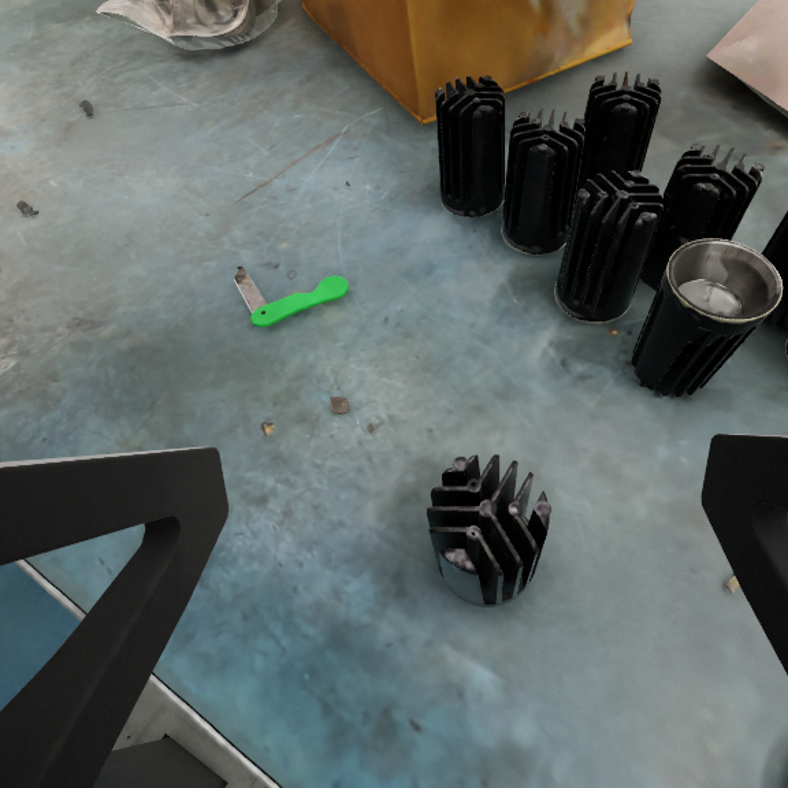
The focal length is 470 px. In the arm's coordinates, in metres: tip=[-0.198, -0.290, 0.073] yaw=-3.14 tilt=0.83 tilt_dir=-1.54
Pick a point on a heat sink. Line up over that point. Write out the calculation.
Heat sink: pixel (706, 307)
Where the gripper would land: (474, 579)
Gap right in the picture: about 0.115 m
Gap up in the picture: about 0.120 m
Picture right, in the arm's axes = (cos(yaw), sin(yaw)) = (cos(-3.14), sin(-3.14)) = (-1.000, -0.002)
Picture up, in the arm's axes = (-sin(yaw), cos(yaw)) = (0.002, -1.000)
Move = gap right * picture right + gap up * picture up = 0.115 * (-1.000, -0.002) + 0.120 * (0.002, -1.000) = (-0.115, -0.120) m
New position = tip + move = (-0.198, -0.290) + (-0.115, -0.120) = (-0.313, -0.410) m
Length of the move = sqrt((-0.115)^2 + (-0.120)^2) = 0.166 m
Lined up before the move (within 0.02 m)? 0.166 >= 0.02, so no
